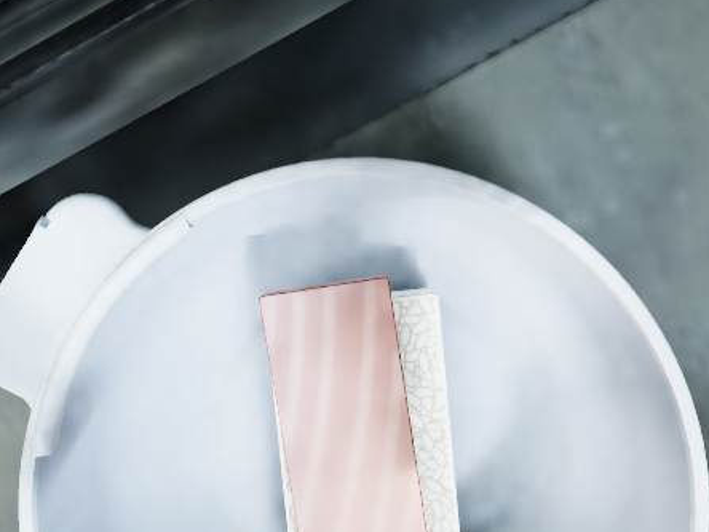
(1) What's the z-distance of the spot at pixel column 598, row 369 from the camera? Answer in a sentence.
Solution: Relative to the camera, the spot at pixel column 598, row 369 sits at a depth of 14.7 cm.
(2) farther from camera: the spot at pixel column 419, row 444 than the spot at pixel column 687, row 261? Reply YES or NO.
Solution: NO
(3) Estimate the camera's range to the spot at pixel column 269, row 435. Answer in a sentence.
Solution: The picture puts the spot at pixel column 269, row 435 at a depth of 16.9 cm.
